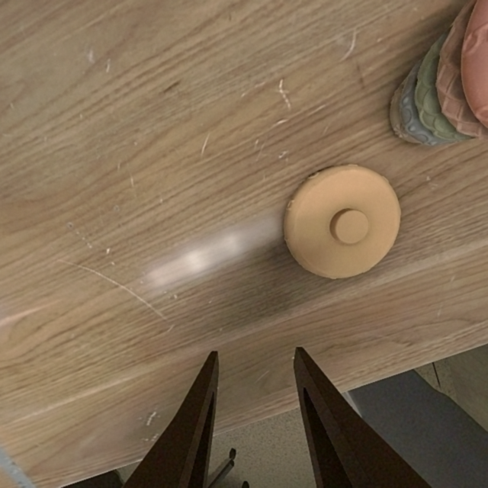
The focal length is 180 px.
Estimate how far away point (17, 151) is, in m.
0.146
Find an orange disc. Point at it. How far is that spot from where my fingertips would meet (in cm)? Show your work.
Where the fingertips would meet: at (256, 356), depth ≈ 9.0 cm
Orange disc: at (334, 245), depth ≈ 14.5 cm
Forward = object depth - fingertip depth = 14.5 - 9.0 = 5.5 cm
Right of the fingertips ≈ 6.7 cm
Down from the fingertips ≈ -5.6 cm
Total distance = sqrt(forward^2 + right^2 + down^2) = sqrt(5.5^2 + 6.7^2 + (-5.6)^2) = 10.3 cm
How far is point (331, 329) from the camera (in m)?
0.181
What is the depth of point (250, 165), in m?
0.149
